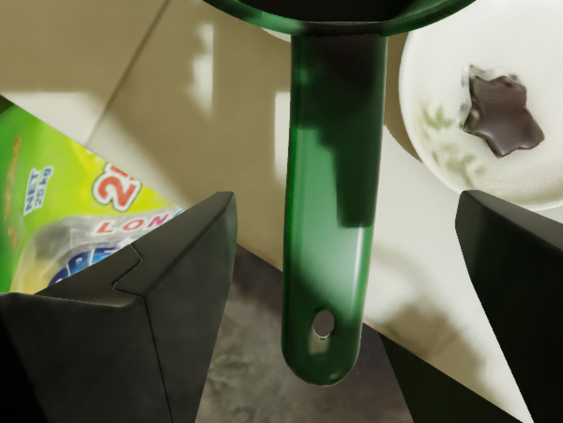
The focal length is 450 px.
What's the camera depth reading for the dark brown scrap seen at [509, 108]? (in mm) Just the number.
212
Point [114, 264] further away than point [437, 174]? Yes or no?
no
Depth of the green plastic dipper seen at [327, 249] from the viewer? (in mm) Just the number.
140
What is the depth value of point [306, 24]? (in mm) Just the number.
127
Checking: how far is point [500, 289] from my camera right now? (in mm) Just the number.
86
